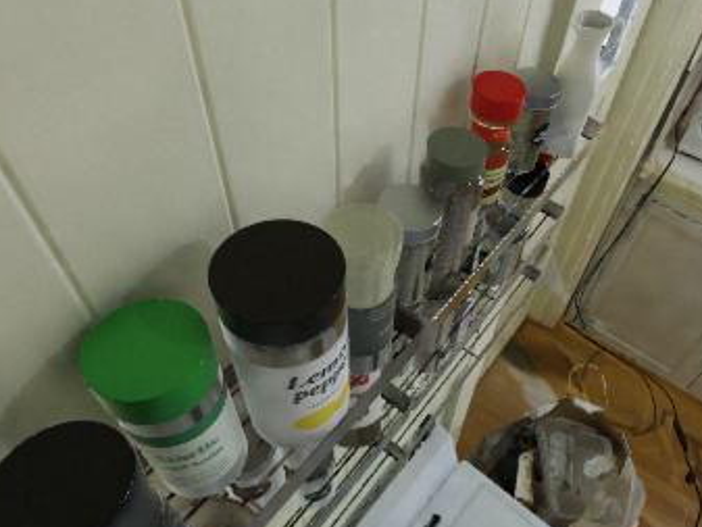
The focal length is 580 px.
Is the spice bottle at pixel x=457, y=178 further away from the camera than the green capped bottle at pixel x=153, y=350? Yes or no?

Yes

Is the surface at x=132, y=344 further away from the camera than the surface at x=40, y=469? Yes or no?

Yes

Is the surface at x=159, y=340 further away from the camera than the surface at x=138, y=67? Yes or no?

Yes

